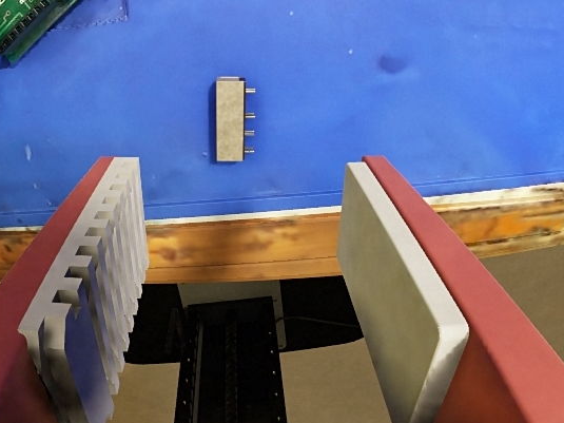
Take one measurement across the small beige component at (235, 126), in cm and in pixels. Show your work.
True size: about 2.3 cm
Edges: (235, 77), (235, 161)
Size in the image = 161 - 77 = 84 px
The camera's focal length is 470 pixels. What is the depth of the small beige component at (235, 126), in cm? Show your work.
Distance from the camera = focal length * true size / size in the image = 470 * 2.3 / 84 = 12.9 cm
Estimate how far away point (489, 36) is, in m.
0.124
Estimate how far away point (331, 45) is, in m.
0.125
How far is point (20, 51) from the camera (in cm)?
11.8
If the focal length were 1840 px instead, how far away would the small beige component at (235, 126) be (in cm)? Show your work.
Distance from the camera = focal length * true size / size in the image = 1840 * 2.3 / 84 = 50.4 cm
